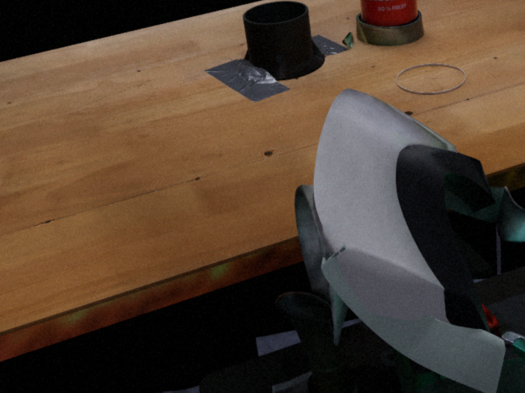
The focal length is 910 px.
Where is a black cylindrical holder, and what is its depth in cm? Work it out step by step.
Pixel: (257, 73)
Edges: (221, 81), (309, 21)
Size in pixels = √((309 - 221)² + (81 - 21)²) = 107 px
True size ≈ 12.9 cm
Distance = focal length · true size / size in pixels = 910 · 12.9 / 107 = 109.7 cm
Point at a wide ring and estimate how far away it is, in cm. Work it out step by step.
Pixel: (390, 35)
Edges: (356, 30), (423, 27)
Size in pixels = √((423 - 356)² + (30 - 27)²) = 67 px
True size ≈ 8.5 cm
Distance = focal length · true size / size in pixels = 910 · 8.5 / 67 = 115.4 cm
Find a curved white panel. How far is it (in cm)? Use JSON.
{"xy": [407, 238], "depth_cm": 45.7}
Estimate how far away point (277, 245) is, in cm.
78.2
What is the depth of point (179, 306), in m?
1.77
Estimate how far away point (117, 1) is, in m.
1.50
